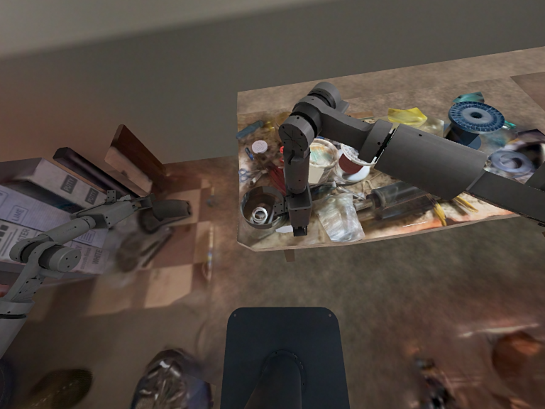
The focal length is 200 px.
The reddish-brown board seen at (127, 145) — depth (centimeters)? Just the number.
138.6

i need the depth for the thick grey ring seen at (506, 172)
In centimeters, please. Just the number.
56.3

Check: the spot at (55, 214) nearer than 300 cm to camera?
Yes.

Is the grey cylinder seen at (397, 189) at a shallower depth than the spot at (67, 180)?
Yes.

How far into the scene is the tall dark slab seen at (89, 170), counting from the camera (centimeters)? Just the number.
120.2

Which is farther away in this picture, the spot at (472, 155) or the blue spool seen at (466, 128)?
blue spool seen at (466, 128)

